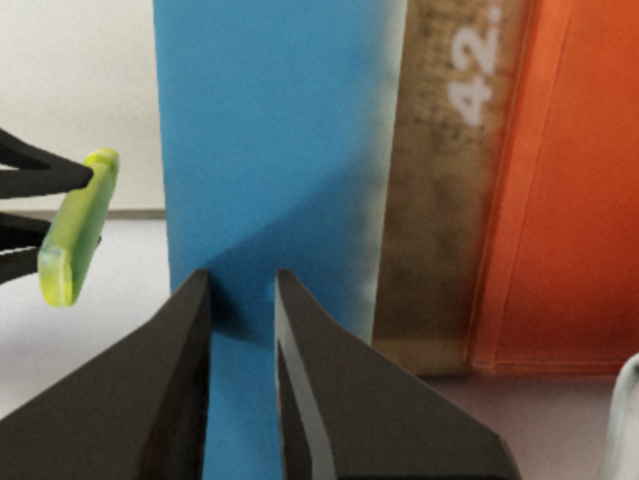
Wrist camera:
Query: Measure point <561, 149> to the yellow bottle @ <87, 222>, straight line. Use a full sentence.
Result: The estimated distance from the yellow bottle @ <87, 222> to point <561, 149> is 0.280 meters.
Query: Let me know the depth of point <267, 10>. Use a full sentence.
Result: The camera sees point <267, 10> at a depth of 0.125 meters.
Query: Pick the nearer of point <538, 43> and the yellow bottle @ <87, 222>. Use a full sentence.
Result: Depth-wise, of point <538, 43> and the yellow bottle @ <87, 222>, the nearer is the yellow bottle @ <87, 222>.
